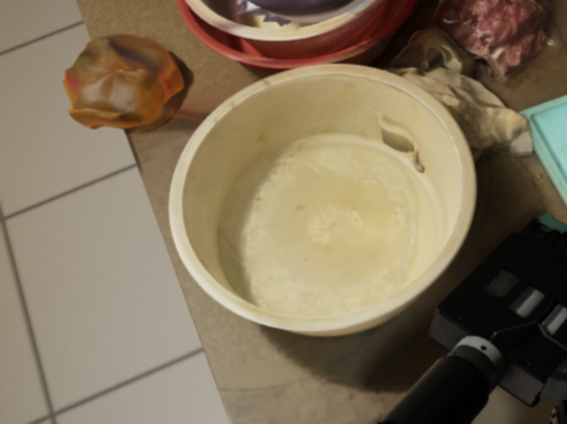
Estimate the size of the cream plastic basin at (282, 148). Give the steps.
Actual size: about 34.0 cm
Edges: (218, 301), (428, 92)
Apparent size = sqrt((428 - 218)^2 + (301 - 92)^2) = 296 px
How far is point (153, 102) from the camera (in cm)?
118.3
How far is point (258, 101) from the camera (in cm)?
109.0
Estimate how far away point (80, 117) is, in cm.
118.7
